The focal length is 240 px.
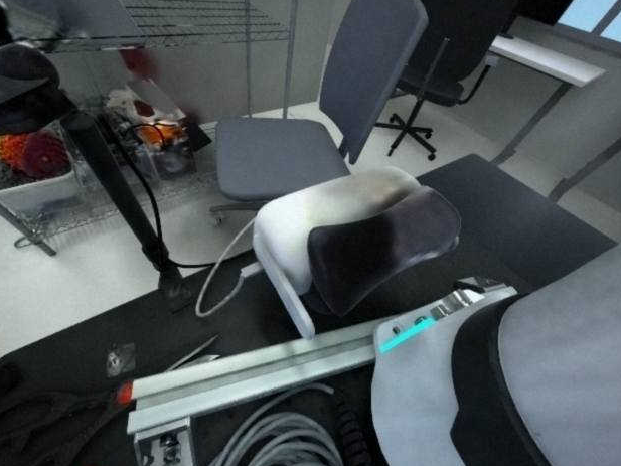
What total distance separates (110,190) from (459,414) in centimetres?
28.3

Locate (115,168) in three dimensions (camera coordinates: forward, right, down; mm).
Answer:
(183, -147, -48)

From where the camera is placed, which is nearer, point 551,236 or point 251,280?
point 251,280

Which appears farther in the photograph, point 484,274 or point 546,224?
point 546,224

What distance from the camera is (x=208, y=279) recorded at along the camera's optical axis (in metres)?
0.304

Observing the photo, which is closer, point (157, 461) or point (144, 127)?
point (157, 461)

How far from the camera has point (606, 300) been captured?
87 mm

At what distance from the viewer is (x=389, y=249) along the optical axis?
18.9cm

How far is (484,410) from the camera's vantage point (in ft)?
0.391

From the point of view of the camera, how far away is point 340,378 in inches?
10.66

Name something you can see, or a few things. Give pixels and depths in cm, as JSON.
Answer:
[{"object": "office chair", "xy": [361, 95], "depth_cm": 79.5}, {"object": "coiled grey cable", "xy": [290, 425], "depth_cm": 22.9}]

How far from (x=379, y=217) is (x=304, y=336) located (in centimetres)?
11.5

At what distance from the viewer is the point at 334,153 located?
97.6cm

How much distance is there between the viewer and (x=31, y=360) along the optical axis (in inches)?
9.68

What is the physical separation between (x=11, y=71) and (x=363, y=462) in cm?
35.3

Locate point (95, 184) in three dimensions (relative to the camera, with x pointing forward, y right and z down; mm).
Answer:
(1042, -925, -207)

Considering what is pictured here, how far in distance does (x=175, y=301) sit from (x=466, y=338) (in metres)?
0.301

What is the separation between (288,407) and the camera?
0.247m
